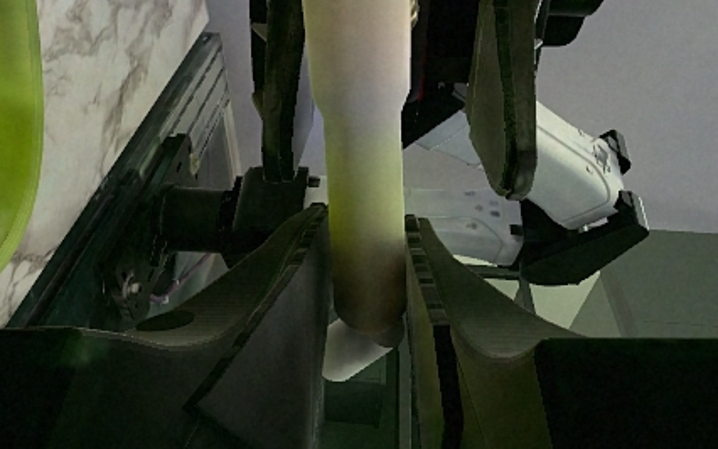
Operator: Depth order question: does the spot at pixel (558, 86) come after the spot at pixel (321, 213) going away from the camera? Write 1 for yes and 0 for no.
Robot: 1
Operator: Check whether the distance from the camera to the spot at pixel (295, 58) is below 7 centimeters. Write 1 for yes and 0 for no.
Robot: 0
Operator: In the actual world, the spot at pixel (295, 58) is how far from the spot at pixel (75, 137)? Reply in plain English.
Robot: Going straight from the spot at pixel (295, 58) to the spot at pixel (75, 137) covers 33.2 centimeters.
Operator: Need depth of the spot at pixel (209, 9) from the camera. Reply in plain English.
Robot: The distance from the camera to the spot at pixel (209, 9) comes out to 68.3 centimeters.
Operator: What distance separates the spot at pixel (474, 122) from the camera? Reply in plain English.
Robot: In this image, the depth of the spot at pixel (474, 122) is roughly 14.9 centimeters.
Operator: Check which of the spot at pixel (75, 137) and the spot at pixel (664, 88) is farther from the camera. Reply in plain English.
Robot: Between the spot at pixel (75, 137) and the spot at pixel (664, 88), the greater distance from the camera belongs to the spot at pixel (664, 88).
